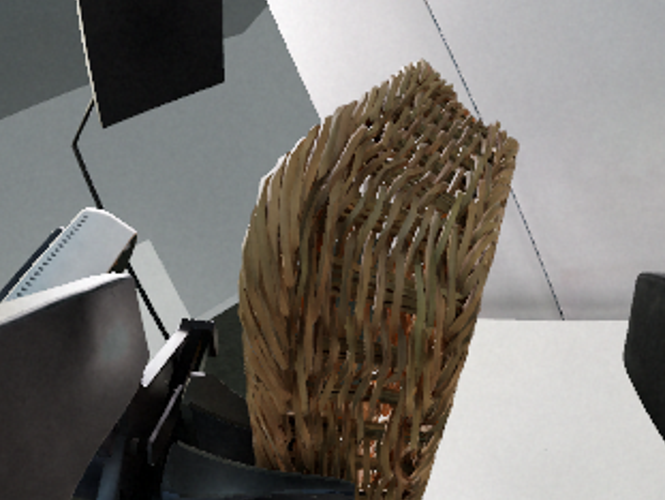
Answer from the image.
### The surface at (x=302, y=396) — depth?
about 161 millimeters

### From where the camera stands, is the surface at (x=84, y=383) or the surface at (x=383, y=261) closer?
the surface at (x=84, y=383)

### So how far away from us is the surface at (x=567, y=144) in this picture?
about 617 millimeters

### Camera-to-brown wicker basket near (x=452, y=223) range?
about 148 millimeters

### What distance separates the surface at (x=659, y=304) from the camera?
about 77 millimeters

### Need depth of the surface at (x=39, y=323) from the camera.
about 69 millimeters

